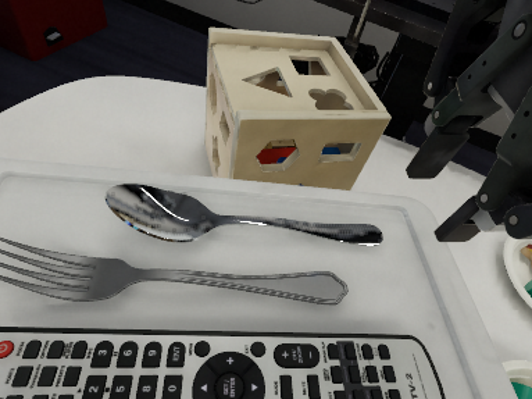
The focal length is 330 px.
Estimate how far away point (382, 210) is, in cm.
26.1
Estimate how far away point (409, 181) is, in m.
0.476
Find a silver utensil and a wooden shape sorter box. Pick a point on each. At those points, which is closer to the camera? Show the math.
Silver utensil: pixel (121, 277), depth ≈ 17.7 cm
Wooden shape sorter box: pixel (232, 82), depth ≈ 30.0 cm
Comparison: 17.7 < 30.0
Closer: silver utensil
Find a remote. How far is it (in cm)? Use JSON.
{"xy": [53, 383], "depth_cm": 13.0}
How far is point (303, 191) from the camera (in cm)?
25.0
